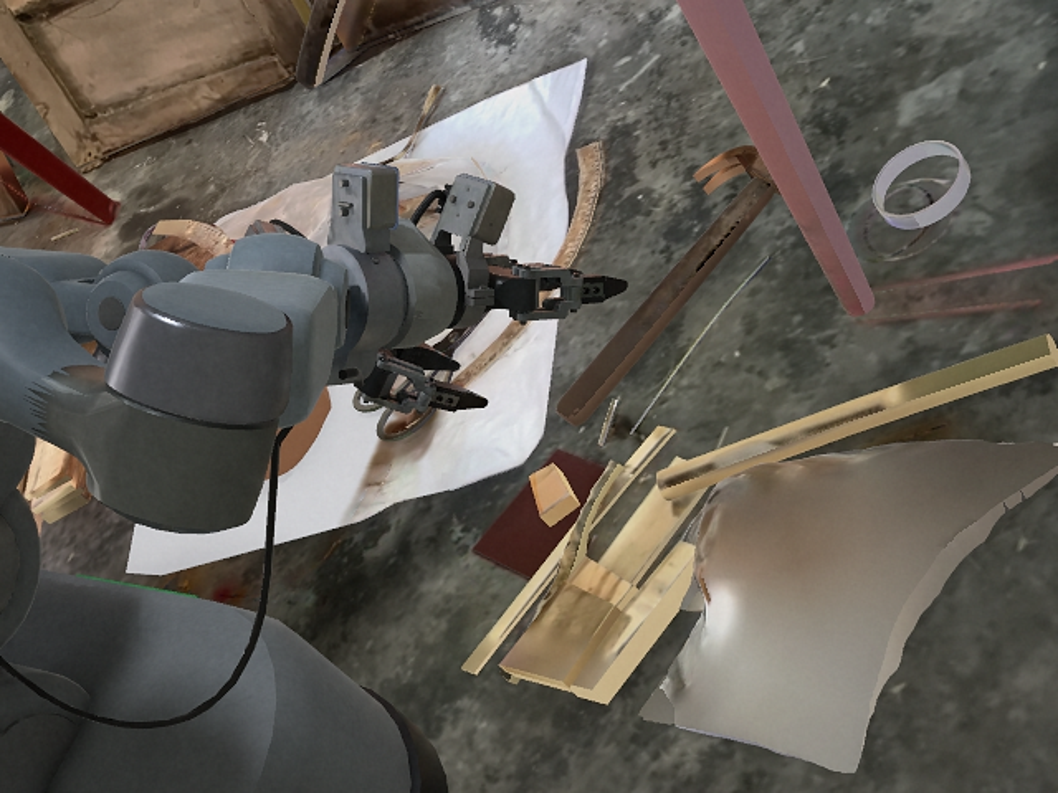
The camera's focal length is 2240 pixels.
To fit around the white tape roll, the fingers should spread 0.08m.
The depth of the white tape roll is 1.93m.
